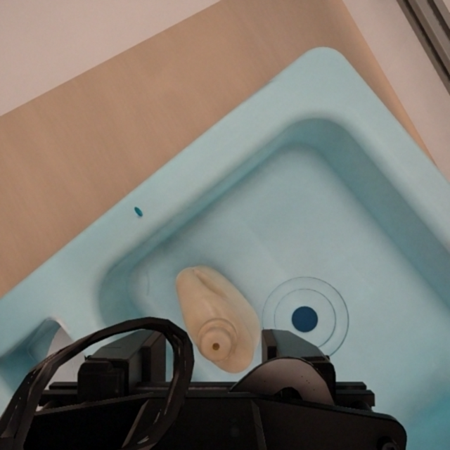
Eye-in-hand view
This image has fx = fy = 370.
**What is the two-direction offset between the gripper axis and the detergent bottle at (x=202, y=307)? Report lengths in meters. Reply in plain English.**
The alignment correction needed for the detergent bottle at (x=202, y=307) in the end effector's frame is 0.006 meters to the left and 0.016 meters up.

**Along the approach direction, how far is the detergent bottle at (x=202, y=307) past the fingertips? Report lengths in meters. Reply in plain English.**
The remaining forward travel before the fingers are even with the detergent bottle at (x=202, y=307) is 0.022 meters.

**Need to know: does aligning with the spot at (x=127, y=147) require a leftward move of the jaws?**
yes

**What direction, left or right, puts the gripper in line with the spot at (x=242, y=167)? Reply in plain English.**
Relative to the end effector, the spot at (x=242, y=167) falls on the right.

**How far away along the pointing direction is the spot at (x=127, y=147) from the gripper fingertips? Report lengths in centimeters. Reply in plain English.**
In the gripper's forward direction, the gap from the tips to the spot at (x=127, y=147) measures 15.0 centimeters.

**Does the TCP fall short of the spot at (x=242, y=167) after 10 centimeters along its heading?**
no

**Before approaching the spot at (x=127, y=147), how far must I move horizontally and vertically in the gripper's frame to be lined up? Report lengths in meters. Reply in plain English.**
The sideways and vertical offset from the gripper's axis to the spot at (x=127, y=147) is 0.077 meters to the left and 0.125 meters up.

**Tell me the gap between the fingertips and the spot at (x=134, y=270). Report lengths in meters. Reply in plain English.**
Distance from the claw tips to the spot at (x=134, y=270) is estimated at 0.114 meters.

